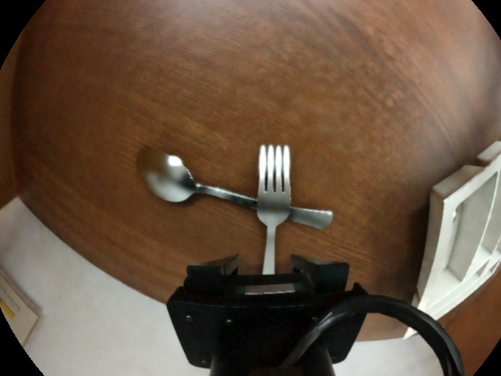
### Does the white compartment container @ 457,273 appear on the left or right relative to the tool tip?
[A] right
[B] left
[A]

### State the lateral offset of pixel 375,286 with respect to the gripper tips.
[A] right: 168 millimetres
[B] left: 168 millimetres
[A]

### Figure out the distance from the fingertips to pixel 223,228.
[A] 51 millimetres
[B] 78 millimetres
[A]

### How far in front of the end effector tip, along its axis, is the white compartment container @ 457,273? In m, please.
0.006 metres

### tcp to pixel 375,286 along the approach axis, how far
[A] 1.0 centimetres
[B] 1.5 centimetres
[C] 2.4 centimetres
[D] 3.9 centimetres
[D]

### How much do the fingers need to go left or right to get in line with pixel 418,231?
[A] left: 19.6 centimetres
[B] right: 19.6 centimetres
[B]

